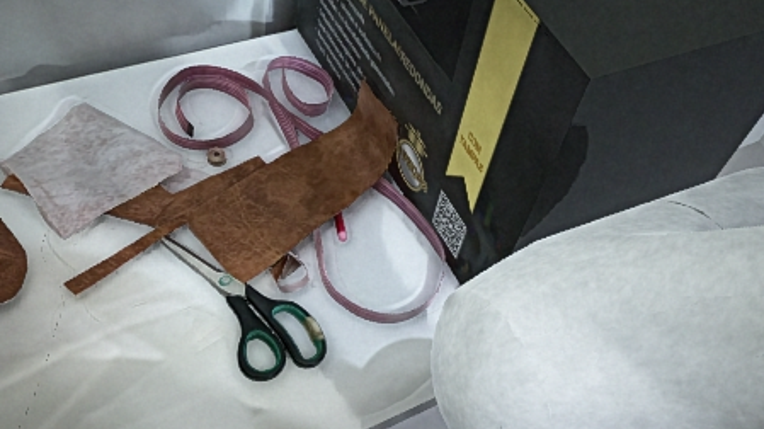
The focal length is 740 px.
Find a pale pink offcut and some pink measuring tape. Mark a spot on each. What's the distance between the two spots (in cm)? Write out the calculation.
Pale pink offcut: pixel (79, 164), depth ≈ 74.5 cm
Pink measuring tape: pixel (196, 72), depth ≈ 84.0 cm
Offset across the image ≈ 14.9 cm
Depth offset = 84.0 - 74.5 = 9.5 cm
Straight-line distance = √(offset across the image² + depth offset²) = √(14.9² + 9.5²) = 17.7 cm
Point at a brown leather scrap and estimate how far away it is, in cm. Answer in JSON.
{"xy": [351, 154], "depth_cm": 79.6}
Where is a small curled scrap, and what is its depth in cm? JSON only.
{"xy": [293, 263], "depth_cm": 73.1}
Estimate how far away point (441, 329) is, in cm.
31.3
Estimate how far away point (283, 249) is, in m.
0.72
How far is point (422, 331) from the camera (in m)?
0.72
